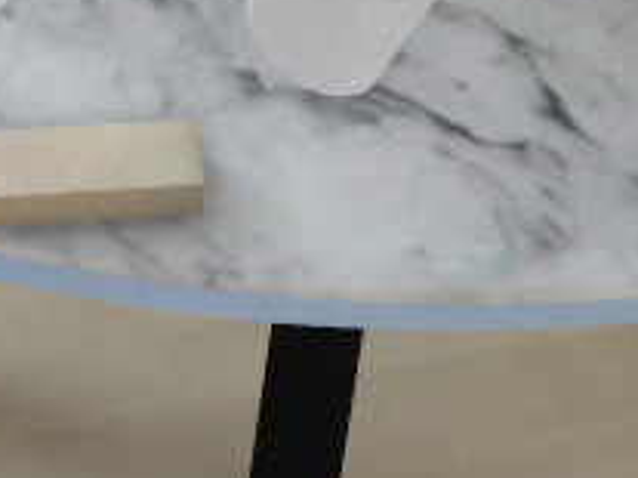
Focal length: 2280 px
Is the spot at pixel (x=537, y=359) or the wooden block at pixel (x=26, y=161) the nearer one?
the wooden block at pixel (x=26, y=161)

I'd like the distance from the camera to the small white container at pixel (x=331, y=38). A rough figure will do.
0.68m

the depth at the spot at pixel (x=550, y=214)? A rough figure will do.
0.69m

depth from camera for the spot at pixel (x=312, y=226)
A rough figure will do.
0.67m

